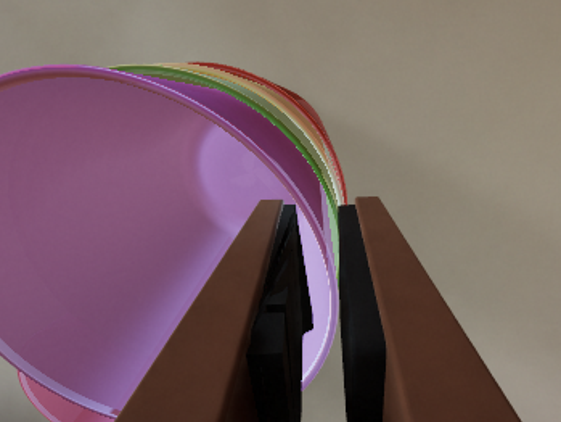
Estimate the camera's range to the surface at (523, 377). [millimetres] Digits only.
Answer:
210
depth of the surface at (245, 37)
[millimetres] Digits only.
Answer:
174
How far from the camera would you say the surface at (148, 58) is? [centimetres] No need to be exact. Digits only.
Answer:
19
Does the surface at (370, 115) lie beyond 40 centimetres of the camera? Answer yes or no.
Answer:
no
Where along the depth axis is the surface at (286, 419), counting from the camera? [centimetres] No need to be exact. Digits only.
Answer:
3
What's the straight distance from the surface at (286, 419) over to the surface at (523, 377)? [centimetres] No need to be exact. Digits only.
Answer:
25
